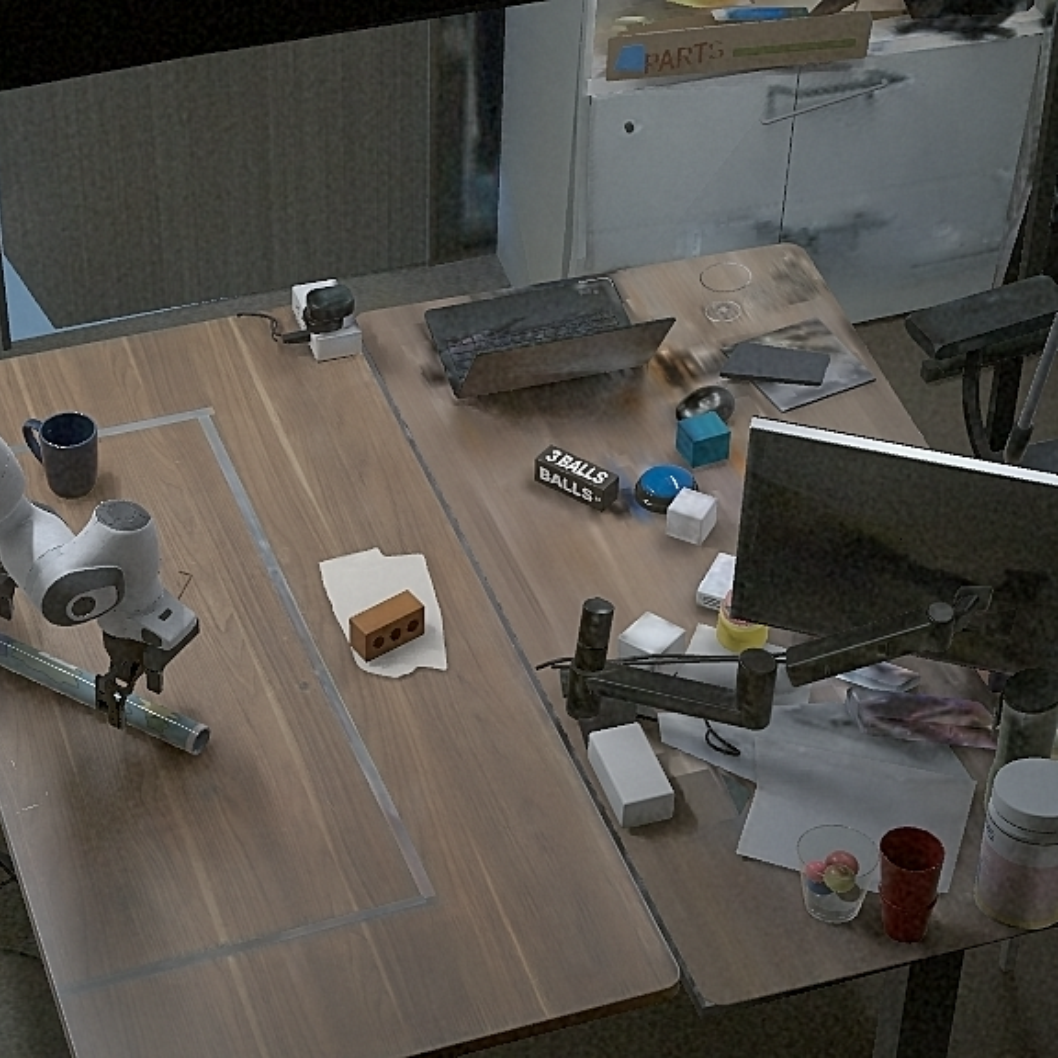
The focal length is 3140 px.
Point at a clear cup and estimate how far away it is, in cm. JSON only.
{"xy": [847, 895], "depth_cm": 393.5}
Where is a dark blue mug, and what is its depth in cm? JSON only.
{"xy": [59, 441], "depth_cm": 456.1}
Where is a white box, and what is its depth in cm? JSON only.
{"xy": [638, 799], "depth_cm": 408.3}
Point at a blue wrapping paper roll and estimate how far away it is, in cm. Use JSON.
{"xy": [32, 662], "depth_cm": 424.0}
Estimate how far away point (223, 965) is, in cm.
387.5
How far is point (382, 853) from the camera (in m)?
4.014
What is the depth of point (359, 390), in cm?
473.5
